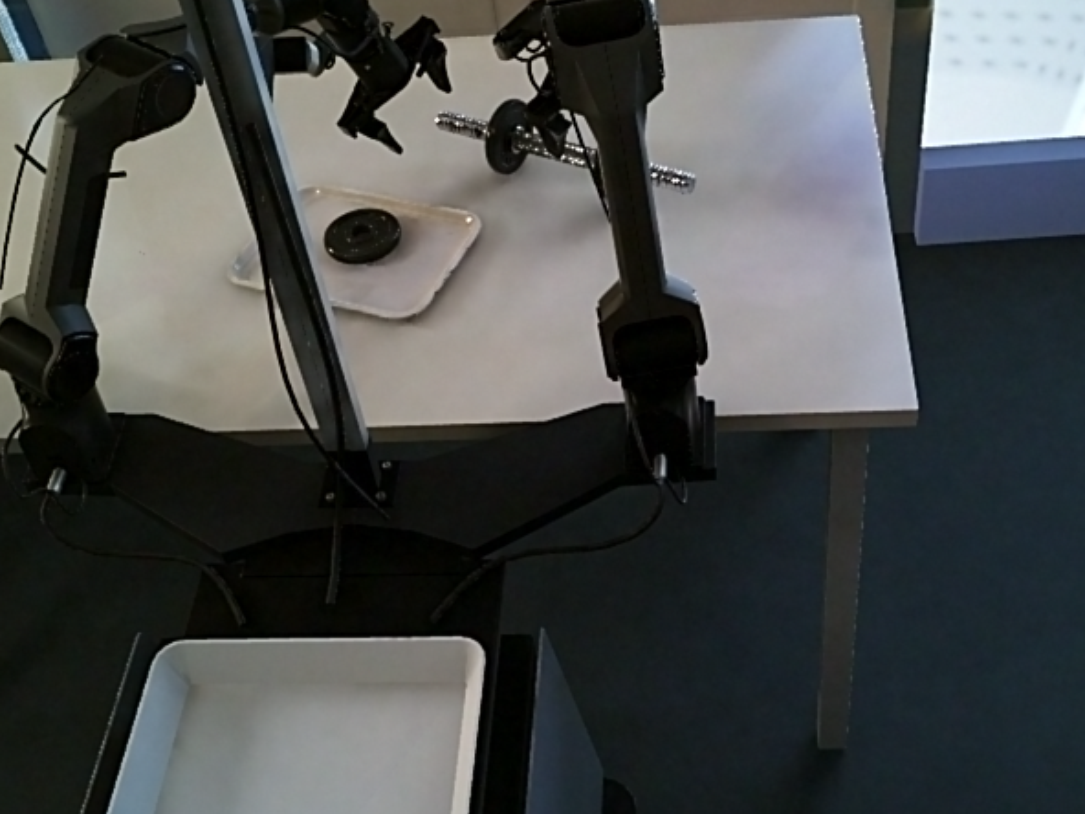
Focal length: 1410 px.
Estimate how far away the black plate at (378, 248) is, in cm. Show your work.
True size ≈ 9.3 cm
Opposite edges: (324, 235), (400, 235)
Apparent size = 400 − 324 = 76 px
Depth = focal length × true size / apparent size = 1410 × 9.3 / 76 = 172.5 cm
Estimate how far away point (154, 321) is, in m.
1.64
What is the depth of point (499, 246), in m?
1.68
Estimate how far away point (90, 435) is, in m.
1.42
